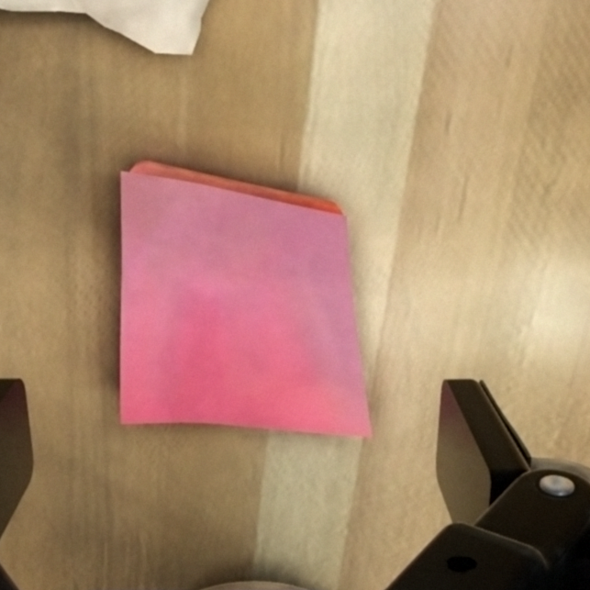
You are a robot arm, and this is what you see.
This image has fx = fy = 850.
Input: How far away from the viewer does the spot at column 244, row 440 sit?
Output: 233 millimetres
Input: How much distance separates the camera from the spot at column 161, row 580?
Output: 249 millimetres
Input: Calculate the distance from the spot at column 194, row 428 to the spot at column 3, row 302.
Output: 60 millimetres
Input: Distance between the spot at column 244, row 440 and the spot at column 64, row 111 please
Output: 98 millimetres
Input: The spot at column 576, row 413 from the spot at column 161, row 580, distance?
Output: 128 millimetres
Input: Which is closer to the camera if you compare the spot at column 576, row 413 and the spot at column 64, row 111?
Output: the spot at column 64, row 111
